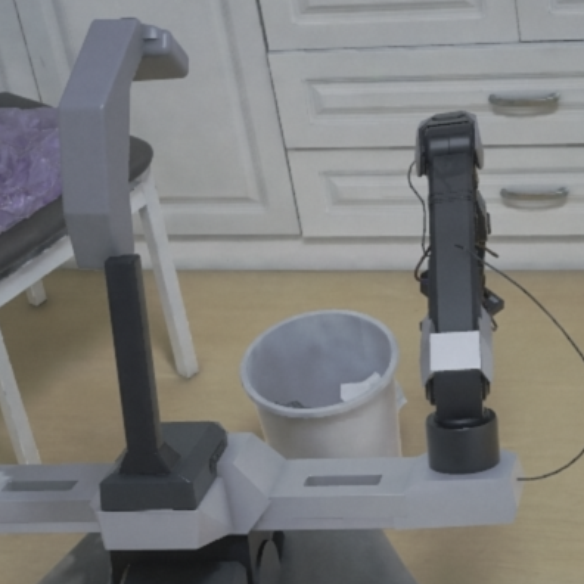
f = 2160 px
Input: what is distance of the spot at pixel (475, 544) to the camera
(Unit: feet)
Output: 10.1
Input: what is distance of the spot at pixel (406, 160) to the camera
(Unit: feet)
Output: 11.3
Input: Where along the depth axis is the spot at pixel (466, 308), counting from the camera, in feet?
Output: 8.2
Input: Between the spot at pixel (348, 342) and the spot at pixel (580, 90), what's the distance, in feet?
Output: 1.8
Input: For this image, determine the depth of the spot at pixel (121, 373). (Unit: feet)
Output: 7.9
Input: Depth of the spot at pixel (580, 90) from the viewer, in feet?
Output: 10.8
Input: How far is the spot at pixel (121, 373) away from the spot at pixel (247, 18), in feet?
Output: 3.6
